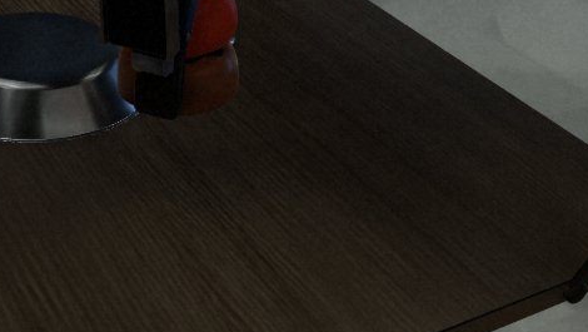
<question>For this image, is the surface at <405, 273> less than 80 centimeters away from the camera?</question>
<answer>yes</answer>
<question>For this image, is the surface at <402, 34> less than 38 centimeters away from the camera?</question>
<answer>no</answer>
<question>For this image, is the steel frying pan @ <43, 75> less than 40 centimeters away from the camera?</question>
<answer>no</answer>
<question>For this image, is the surface at <233, 18> less than 60 centimeters away from the camera?</question>
<answer>yes</answer>
<question>For this image, is the surface at <547, 306> less than 20 centimeters away from the camera?</question>
<answer>no</answer>
